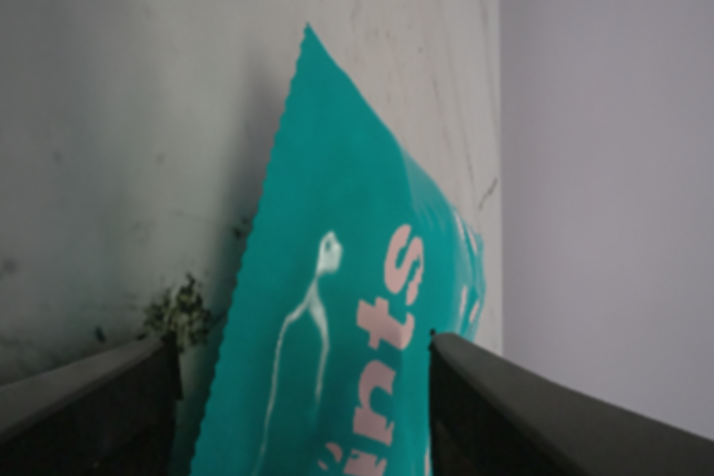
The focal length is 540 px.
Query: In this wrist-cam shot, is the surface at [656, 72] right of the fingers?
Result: Yes
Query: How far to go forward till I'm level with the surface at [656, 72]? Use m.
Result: Approximately 0.327 m
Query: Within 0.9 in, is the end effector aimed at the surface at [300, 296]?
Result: Yes
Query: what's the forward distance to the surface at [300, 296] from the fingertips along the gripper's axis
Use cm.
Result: Approximately 0.8 cm
